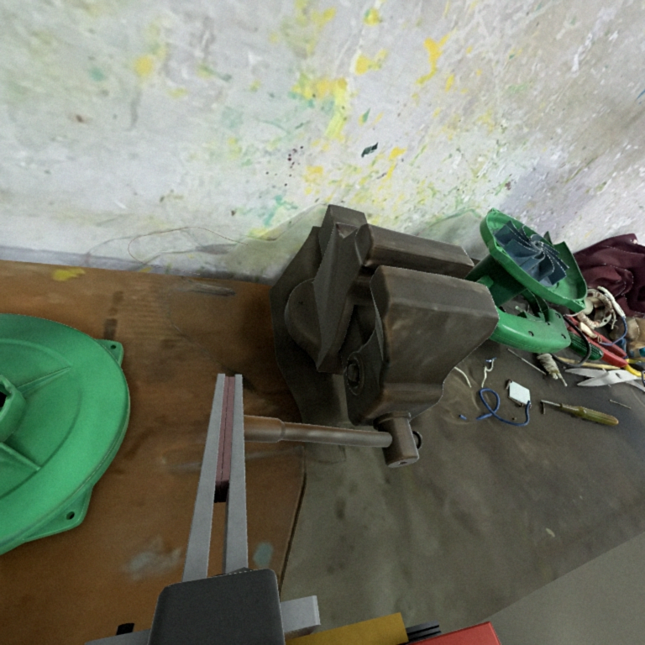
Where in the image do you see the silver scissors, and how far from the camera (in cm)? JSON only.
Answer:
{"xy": [595, 381], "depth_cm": 50.2}

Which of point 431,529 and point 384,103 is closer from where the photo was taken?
point 431,529

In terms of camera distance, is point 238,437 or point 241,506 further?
point 238,437

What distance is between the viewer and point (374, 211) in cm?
44.4

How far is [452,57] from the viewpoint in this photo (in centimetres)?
31.3

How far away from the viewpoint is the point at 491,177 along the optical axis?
446 mm

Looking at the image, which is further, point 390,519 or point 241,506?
point 390,519

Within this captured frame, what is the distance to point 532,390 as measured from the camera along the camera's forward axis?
45.2 cm

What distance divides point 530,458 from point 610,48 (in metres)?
0.499

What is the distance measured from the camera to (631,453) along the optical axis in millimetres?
424

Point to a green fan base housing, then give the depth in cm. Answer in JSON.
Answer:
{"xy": [506, 262], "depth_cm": 37.0}

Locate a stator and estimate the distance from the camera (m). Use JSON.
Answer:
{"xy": [604, 301], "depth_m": 0.592}

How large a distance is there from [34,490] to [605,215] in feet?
2.954

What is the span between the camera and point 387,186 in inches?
16.38

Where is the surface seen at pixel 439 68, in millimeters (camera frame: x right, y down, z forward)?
(128, -277, 318)

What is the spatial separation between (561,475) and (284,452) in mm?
346

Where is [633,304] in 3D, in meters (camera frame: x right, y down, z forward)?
(0.642, -0.037, 0.602)

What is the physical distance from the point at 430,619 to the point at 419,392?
0.175m

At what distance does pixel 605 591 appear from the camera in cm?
104.3

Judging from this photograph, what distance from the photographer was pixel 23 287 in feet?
0.923
